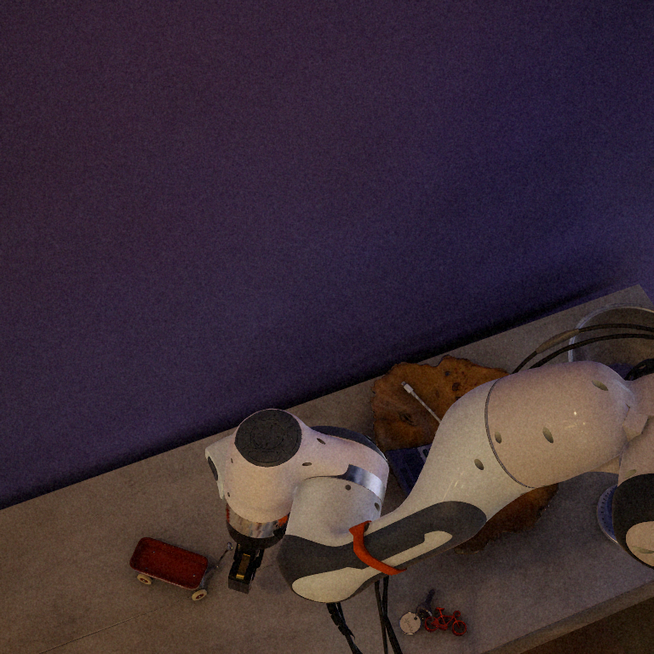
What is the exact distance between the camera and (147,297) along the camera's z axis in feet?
4.751

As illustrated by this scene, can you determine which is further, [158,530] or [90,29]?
[158,530]

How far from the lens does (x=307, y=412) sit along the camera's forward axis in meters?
1.777

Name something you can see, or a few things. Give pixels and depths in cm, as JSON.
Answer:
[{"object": "keys", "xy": [408, 625], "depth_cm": 158.8}, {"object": "red toy wagon", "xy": [185, 576], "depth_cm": 160.1}]

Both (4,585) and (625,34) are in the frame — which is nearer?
(625,34)

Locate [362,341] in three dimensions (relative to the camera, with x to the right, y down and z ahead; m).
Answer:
(0.052, 0.021, 1.752)

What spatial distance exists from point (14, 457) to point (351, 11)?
0.767m

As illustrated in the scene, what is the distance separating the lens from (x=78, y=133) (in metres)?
1.189

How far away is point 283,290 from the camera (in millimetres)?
1562

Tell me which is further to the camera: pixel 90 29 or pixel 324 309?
pixel 324 309

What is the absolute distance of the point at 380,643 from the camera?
1.578m

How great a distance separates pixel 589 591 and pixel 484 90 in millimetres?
694

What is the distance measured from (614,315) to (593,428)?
0.807m

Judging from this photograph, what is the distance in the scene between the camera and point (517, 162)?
1560mm

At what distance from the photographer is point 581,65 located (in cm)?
145.7

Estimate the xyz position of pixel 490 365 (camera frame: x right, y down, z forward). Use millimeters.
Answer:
(251, 59, 1827)

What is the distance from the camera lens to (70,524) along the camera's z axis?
1.671 m

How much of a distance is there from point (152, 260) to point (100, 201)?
134mm
